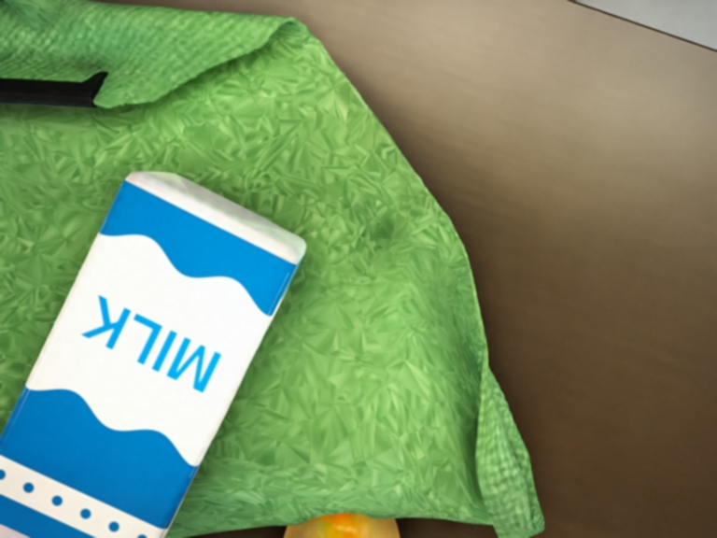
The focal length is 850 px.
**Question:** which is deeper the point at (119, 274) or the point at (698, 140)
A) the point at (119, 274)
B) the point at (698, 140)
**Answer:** B

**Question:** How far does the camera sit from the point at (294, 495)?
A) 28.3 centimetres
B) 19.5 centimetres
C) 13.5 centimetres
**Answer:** B

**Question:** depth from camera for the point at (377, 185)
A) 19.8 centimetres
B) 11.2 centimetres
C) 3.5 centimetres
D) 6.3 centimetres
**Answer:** A

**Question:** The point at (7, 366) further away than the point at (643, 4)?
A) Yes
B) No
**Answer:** B

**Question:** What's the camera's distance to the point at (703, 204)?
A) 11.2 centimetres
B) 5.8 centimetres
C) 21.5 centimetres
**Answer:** C

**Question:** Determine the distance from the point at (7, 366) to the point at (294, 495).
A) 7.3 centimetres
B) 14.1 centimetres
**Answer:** A

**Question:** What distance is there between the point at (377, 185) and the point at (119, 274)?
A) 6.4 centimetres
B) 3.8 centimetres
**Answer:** A

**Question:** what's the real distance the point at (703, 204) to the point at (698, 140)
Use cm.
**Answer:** 1.6 centimetres.

